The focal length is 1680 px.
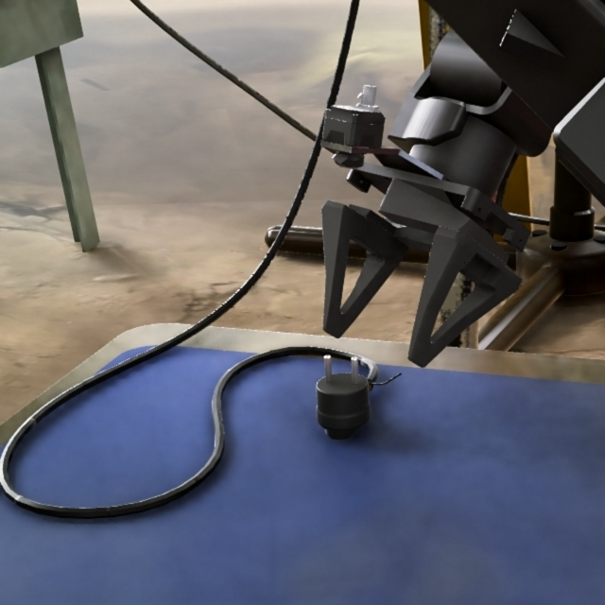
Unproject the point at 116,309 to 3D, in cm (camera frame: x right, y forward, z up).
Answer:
(-18.9, 171.2, -0.7)

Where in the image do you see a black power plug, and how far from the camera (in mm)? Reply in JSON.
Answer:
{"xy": [336, 397], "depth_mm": 974}

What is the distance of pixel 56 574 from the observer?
0.85 meters

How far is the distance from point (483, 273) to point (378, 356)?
0.503 feet

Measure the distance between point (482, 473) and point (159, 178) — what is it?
1.31m

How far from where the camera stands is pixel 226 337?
115.9 cm

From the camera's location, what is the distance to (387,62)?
2.82 m

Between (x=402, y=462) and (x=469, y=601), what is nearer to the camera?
(x=469, y=601)

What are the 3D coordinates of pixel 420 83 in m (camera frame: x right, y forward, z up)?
(0.071, 1.021, 0.133)

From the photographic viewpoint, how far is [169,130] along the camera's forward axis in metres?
2.43

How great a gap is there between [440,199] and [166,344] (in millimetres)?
253

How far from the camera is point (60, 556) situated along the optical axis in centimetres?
86.4

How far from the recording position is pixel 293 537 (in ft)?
2.86

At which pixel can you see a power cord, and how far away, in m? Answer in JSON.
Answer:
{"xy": [218, 393], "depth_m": 1.047}

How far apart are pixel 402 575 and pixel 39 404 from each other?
1.071 ft

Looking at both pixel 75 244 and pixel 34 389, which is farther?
pixel 75 244

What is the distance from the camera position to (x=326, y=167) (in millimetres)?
2190

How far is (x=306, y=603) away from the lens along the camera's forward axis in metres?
0.81

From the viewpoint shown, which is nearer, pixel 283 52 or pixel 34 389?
pixel 34 389
